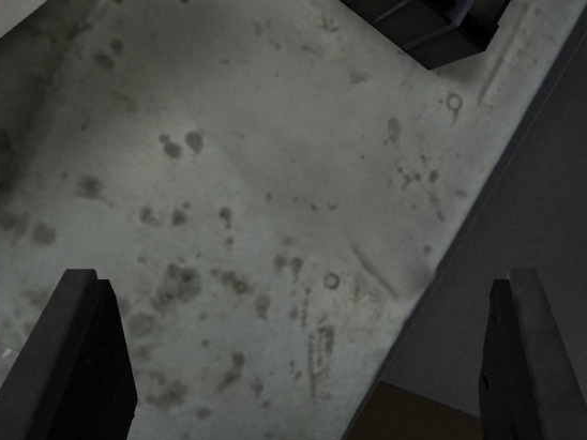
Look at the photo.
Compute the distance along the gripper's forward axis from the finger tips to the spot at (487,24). I'd say 23.5 cm.
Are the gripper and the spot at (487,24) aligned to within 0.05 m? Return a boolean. False
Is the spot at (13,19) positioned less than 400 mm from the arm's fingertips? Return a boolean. True
